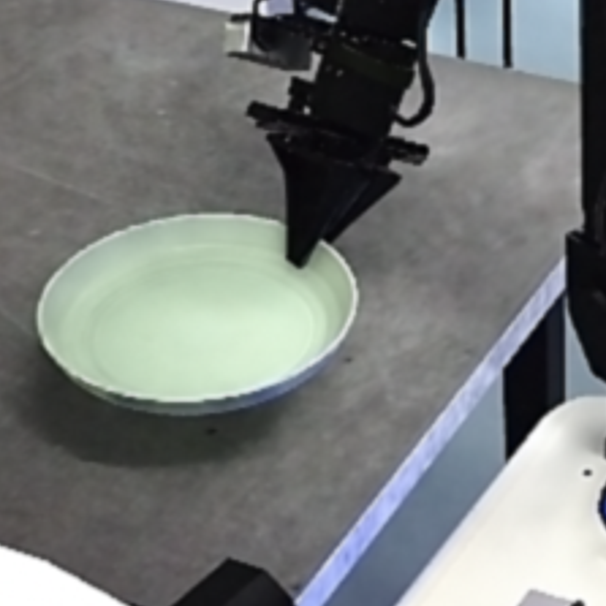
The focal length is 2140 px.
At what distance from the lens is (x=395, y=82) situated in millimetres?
1332

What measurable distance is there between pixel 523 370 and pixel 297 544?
51.5cm

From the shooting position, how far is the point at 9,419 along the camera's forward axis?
1371 millimetres

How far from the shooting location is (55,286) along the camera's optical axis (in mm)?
1349

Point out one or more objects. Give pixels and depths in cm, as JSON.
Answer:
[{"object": "green plate", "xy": [240, 335], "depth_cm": 132.7}]

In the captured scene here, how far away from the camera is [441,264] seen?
1.482 metres

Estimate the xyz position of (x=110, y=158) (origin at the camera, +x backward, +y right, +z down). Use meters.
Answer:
(-1.635, -0.145, -0.109)

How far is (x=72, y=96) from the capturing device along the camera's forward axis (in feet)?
5.645

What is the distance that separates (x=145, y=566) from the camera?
1.244 m

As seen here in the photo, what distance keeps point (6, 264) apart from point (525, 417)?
1.531ft

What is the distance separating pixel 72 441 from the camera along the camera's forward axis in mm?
1348

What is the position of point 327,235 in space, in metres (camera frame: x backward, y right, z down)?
(-1.372, 0.016, -0.043)

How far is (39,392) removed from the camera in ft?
4.571
